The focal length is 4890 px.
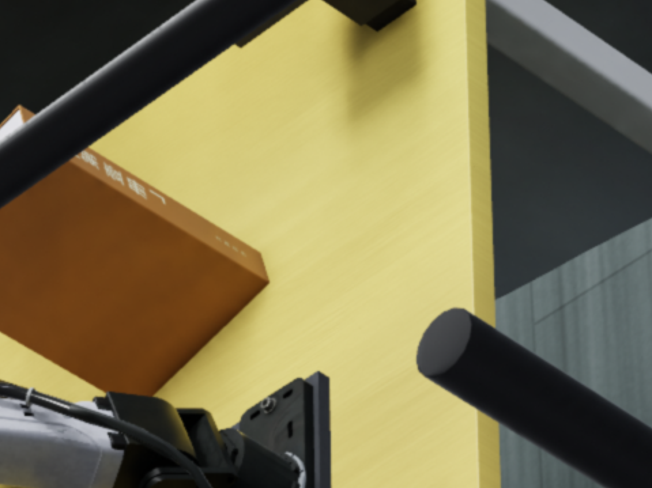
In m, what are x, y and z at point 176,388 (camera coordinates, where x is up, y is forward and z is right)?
(-0.119, 4.045, -0.124)

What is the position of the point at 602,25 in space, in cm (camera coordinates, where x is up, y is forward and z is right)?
(21.9, 488.7, 27.6)

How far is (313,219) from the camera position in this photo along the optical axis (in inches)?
157.91

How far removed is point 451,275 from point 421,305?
0.04 m

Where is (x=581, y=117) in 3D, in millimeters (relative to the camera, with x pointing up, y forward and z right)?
(128, 4943, 258)

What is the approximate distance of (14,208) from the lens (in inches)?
154.04

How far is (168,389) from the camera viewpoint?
13.298ft

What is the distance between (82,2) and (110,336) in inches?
37.22

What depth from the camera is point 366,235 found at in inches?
155.24

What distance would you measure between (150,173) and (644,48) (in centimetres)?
81.0

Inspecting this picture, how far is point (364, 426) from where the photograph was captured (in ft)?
12.54

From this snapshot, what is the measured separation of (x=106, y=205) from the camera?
393.0 centimetres

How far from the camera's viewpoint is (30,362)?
4.23 metres

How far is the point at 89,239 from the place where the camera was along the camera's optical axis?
3948 millimetres

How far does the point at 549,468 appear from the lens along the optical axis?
489.0cm
